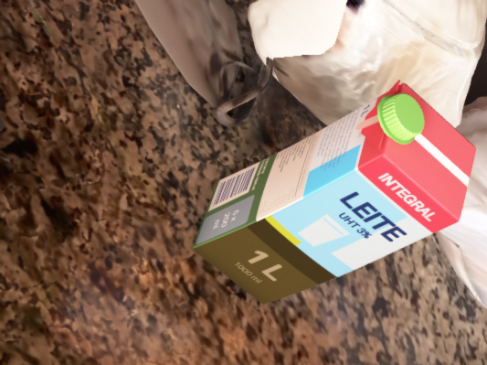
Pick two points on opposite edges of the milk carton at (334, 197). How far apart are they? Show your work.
Physical size: about 10.4 cm
Edges: (302, 140), (370, 262)
Size in pixels = sqrt((370 - 302)^2 + (262 - 140)^2) = 140 px
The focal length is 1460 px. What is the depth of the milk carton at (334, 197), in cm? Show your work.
Depth = focal length * physical size / size in pixels = 1460 * 10.4 / 140 = 108.5 cm
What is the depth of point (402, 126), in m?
0.98
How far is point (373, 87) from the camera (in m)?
1.17
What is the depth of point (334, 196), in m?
1.02
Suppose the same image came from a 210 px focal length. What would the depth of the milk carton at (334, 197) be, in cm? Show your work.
Depth = focal length * physical size / size in pixels = 210 * 10.4 / 140 = 15.6 cm
